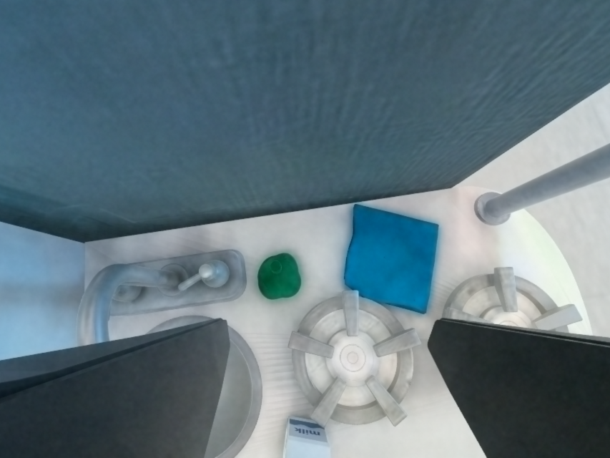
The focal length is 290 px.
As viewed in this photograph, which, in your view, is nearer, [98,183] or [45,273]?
[98,183]

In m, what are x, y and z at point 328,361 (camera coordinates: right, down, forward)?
(0.024, 0.141, 0.313)

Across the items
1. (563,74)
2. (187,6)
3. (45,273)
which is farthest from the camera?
(45,273)

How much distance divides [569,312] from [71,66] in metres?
0.456

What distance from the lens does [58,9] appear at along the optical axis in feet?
0.329

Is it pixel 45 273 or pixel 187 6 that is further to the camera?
pixel 45 273

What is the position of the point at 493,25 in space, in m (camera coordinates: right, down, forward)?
(0.085, -0.093, 0.139)

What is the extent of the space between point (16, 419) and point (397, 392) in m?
0.351

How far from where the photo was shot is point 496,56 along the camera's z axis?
15.9cm

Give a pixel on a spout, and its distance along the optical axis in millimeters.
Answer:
(91, 315), 174 millimeters

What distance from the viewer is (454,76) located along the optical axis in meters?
0.170

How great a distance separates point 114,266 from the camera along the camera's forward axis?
20.7 cm

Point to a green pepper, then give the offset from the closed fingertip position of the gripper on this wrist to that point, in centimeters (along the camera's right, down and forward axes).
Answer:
[273, 278], offset (-4.2, 2.3, 22.6)

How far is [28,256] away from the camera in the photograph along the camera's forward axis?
26.0 cm

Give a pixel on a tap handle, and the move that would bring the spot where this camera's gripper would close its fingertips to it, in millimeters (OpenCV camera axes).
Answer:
[219,270], offset (-98, 13, 211)

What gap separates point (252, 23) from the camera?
118mm

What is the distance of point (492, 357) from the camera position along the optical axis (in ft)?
0.211

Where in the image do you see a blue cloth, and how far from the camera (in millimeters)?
[403,280], 339 millimeters

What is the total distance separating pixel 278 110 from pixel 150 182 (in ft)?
0.497

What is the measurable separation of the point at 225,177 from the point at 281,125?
0.095 metres

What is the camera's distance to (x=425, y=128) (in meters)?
0.226
